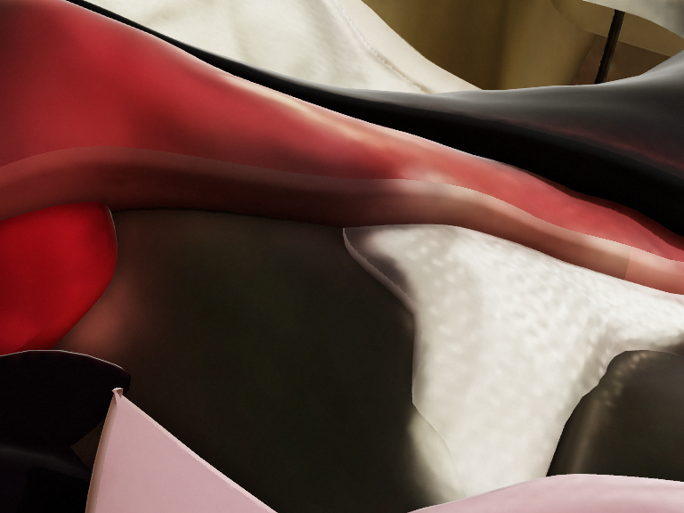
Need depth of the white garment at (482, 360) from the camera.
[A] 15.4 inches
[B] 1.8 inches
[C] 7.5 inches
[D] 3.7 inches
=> [A]
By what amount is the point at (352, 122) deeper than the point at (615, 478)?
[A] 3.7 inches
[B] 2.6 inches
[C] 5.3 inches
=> [B]
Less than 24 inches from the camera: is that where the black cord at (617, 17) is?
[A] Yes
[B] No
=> [B]
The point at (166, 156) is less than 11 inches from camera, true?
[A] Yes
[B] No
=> [B]
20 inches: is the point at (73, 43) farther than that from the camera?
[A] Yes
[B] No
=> [B]
